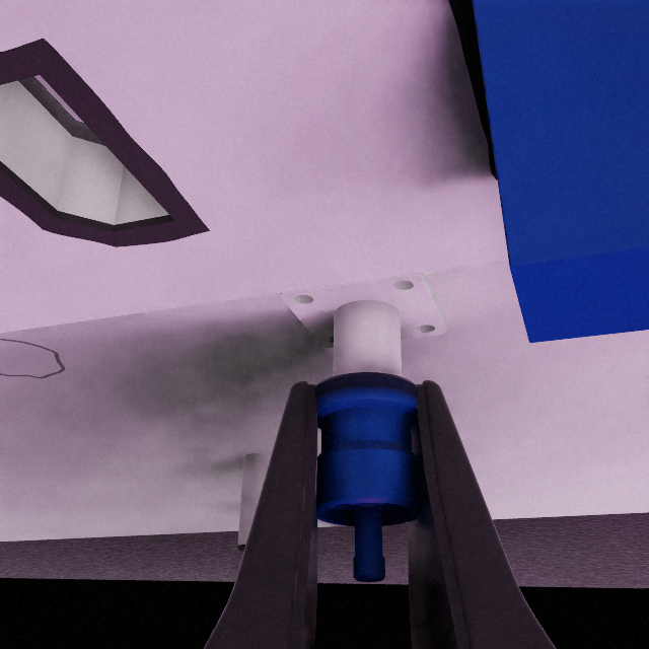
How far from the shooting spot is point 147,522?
23.3cm

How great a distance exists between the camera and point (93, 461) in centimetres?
17.1

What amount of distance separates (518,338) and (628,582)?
0.33 m

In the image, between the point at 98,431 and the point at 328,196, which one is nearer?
the point at 328,196

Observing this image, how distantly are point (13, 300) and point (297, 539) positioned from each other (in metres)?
0.04

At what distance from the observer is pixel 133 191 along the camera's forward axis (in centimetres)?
6.9

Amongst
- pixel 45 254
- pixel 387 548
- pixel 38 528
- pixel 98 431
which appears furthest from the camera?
pixel 387 548

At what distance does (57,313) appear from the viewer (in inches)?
3.26

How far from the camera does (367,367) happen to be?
90 mm

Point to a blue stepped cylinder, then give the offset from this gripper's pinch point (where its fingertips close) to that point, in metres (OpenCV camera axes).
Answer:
(360, 427), offset (-0.002, 0.001, -0.010)

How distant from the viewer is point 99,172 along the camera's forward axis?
69mm

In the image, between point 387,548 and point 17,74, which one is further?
point 387,548

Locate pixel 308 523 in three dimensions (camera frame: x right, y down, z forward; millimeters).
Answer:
(-2, 20, 77)

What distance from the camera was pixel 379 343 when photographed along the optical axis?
91 mm

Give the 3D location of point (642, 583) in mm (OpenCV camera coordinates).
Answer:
(159, 129, 386)

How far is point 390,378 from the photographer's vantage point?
3.43 inches

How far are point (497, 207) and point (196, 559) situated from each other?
1.014 ft

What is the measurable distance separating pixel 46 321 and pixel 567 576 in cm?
34.1
